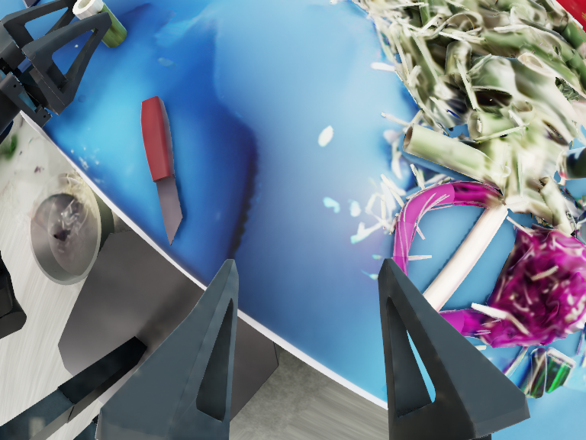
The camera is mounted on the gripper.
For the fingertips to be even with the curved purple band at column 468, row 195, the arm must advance 88 mm.
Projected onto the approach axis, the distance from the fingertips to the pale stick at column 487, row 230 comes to 69 mm.
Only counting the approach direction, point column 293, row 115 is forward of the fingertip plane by 146 mm.
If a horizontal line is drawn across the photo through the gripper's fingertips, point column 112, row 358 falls below it.
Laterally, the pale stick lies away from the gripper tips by 150 mm right.
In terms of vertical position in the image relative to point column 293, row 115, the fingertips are further down.
